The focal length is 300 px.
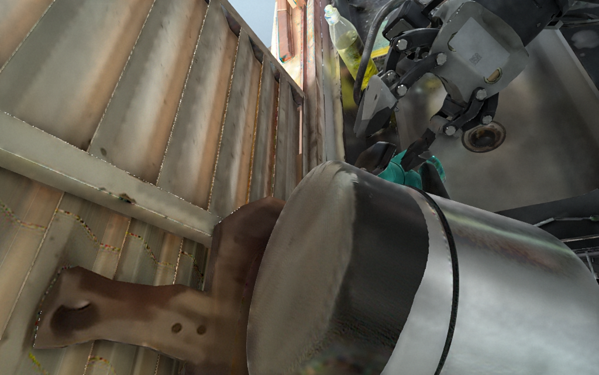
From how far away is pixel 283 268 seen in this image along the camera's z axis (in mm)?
221

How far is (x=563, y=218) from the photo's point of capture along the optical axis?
1.382 feet

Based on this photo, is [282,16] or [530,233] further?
[282,16]

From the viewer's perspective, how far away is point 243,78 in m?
0.425

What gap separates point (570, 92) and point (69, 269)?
812mm

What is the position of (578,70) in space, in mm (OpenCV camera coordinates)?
(483, -203, 526)

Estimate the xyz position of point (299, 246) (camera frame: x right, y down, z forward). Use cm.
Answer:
(0.0, 4.1, 20.7)

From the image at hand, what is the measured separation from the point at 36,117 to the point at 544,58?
0.875 metres

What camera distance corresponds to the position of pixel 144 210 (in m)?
0.245

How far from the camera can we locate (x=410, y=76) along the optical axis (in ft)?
0.739

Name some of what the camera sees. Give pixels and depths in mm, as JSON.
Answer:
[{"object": "cooking pot", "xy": [308, 314], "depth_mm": 158}, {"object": "tap spout", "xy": [368, 50], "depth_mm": 513}]

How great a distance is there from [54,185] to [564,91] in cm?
82.6

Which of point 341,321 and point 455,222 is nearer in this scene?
point 341,321

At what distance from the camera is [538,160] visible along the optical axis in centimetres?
60.7

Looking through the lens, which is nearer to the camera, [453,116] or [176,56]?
[453,116]

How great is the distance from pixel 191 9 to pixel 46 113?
25.2cm

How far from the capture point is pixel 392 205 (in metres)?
0.177

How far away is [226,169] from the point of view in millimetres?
339
